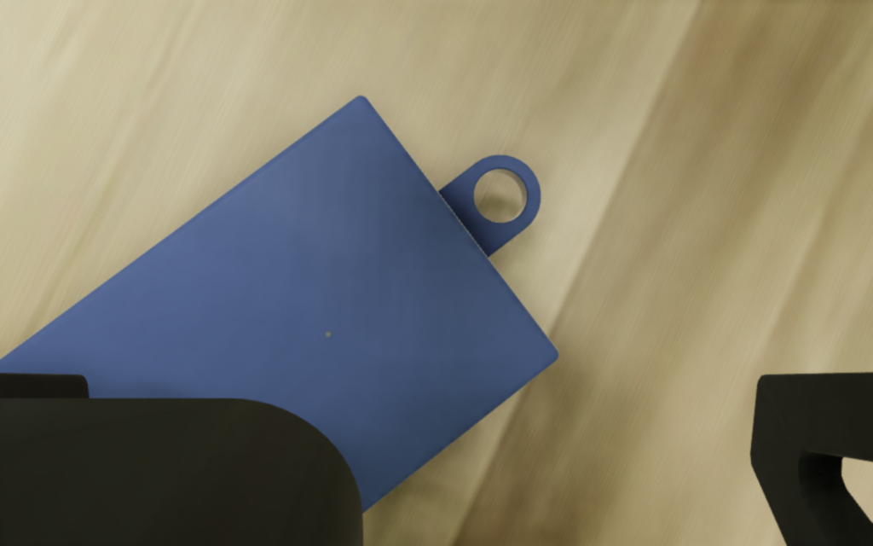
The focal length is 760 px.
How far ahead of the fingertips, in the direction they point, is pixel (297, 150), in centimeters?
5.7 centimeters along the approach axis.
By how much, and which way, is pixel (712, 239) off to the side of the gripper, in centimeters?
Approximately 8.1 centimeters to the right.
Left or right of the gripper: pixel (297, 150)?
Hmm, left.
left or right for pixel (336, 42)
Left.
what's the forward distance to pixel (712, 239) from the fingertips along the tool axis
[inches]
4.2 inches.
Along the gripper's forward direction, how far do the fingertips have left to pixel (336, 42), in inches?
4.4 inches.
